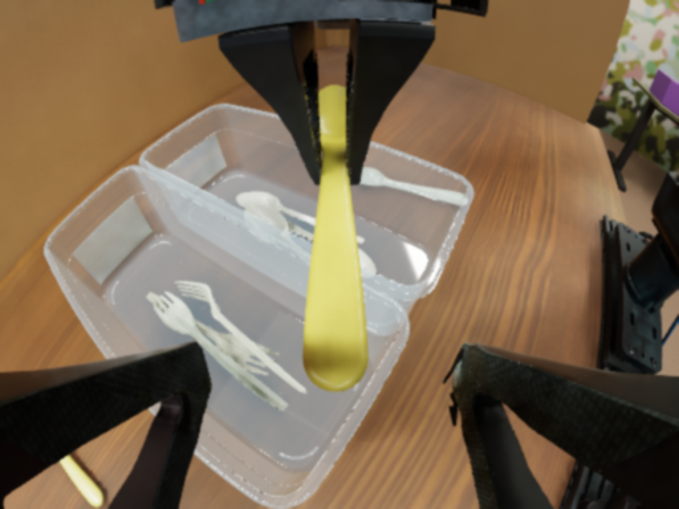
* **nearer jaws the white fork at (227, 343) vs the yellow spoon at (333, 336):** the yellow spoon
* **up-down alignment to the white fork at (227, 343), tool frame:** 9.1 cm down
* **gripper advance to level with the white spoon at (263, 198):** 28.6 cm
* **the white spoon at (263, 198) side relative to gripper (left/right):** left
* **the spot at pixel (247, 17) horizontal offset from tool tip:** 2.2 cm left
